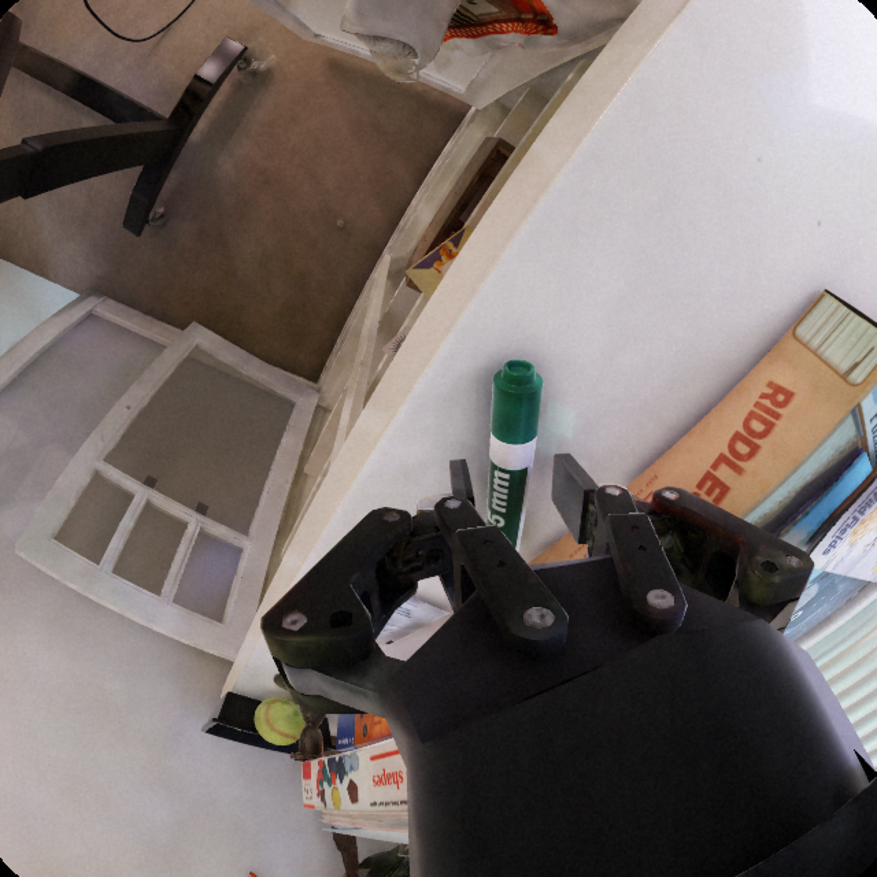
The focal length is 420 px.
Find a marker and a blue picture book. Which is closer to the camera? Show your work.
Marker: pixel (504, 478), depth: about 16.4 cm
Blue picture book: pixel (789, 532), depth: about 13.6 cm
Depths: 13.6 < 16.4
Closer to the camera: blue picture book
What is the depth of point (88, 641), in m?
0.516
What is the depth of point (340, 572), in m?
0.093
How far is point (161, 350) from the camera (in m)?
1.115
